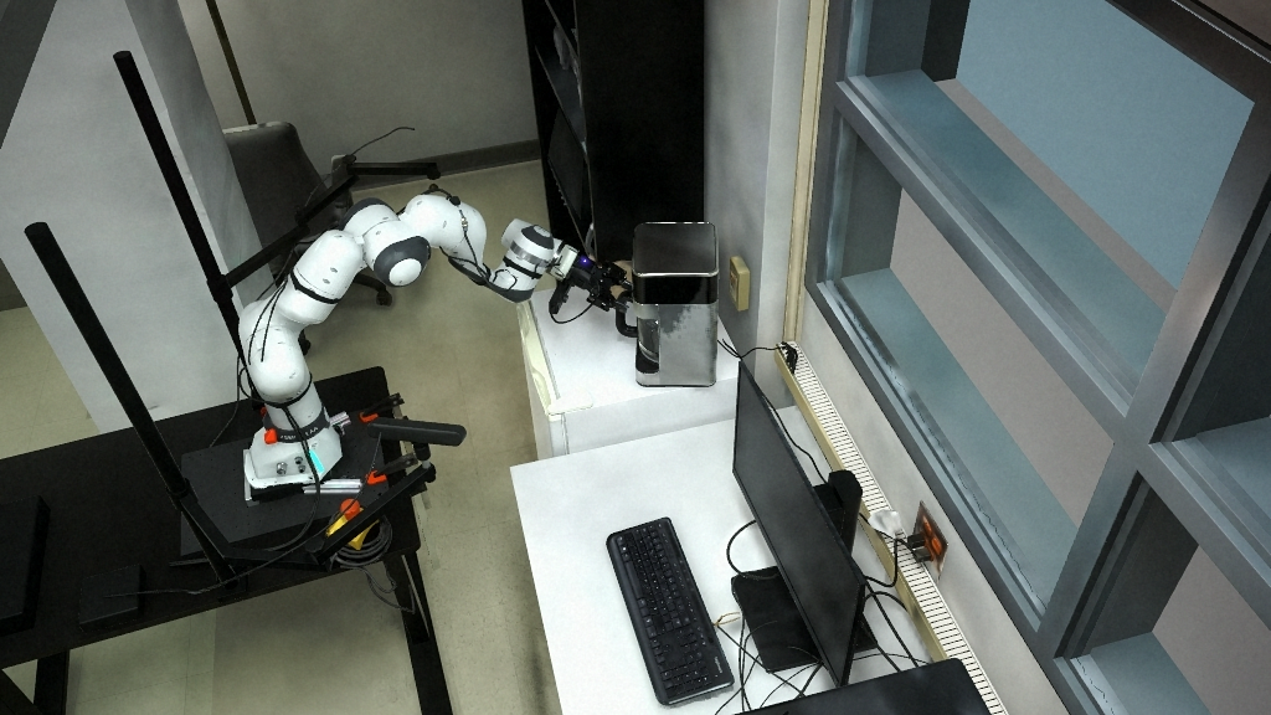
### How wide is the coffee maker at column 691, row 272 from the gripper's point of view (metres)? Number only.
0.2

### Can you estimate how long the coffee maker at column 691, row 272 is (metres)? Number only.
0.4

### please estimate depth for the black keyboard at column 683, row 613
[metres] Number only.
2.2

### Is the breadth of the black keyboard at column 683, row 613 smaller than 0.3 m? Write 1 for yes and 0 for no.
1

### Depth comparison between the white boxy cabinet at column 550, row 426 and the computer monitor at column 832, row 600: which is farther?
white boxy cabinet

